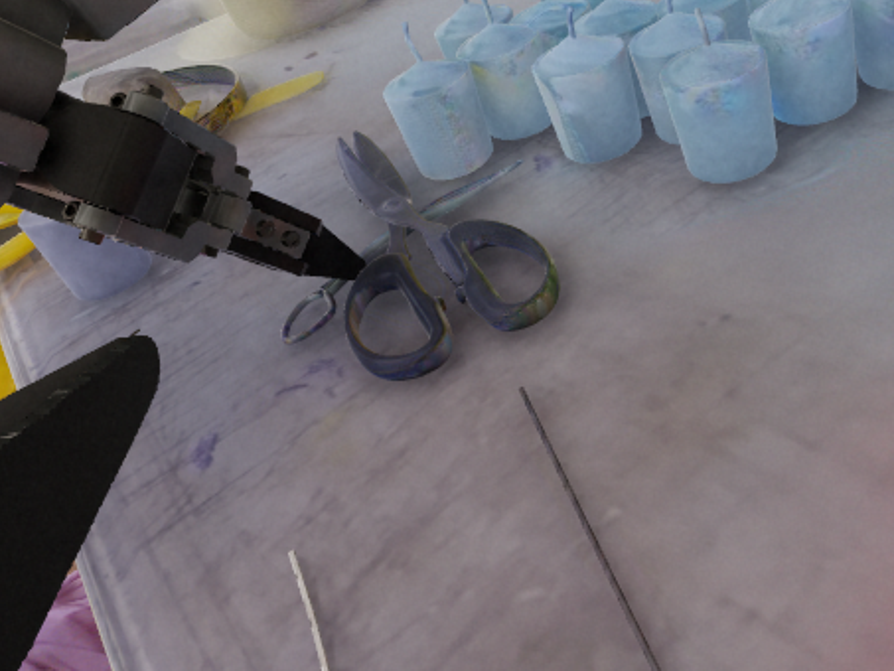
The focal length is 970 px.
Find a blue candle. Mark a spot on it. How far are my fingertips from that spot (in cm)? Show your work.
Where the fingertips would meet: pixel (559, 308), depth ≈ 12.7 cm
Blue candle: pixel (737, 137), depth ≈ 33.9 cm
Forward = object depth - fingertip depth = 33.9 - 12.7 = 21.2 cm
Right of the fingertips ≈ 5.5 cm
Down from the fingertips ≈ -4.6 cm
Distance = √(forward² + right² + down²) = √(21.2² + 5.5² + (-4.6)²) = 22.4 cm
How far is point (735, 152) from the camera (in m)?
0.342
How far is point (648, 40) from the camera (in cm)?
36.9
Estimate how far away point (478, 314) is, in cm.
31.8
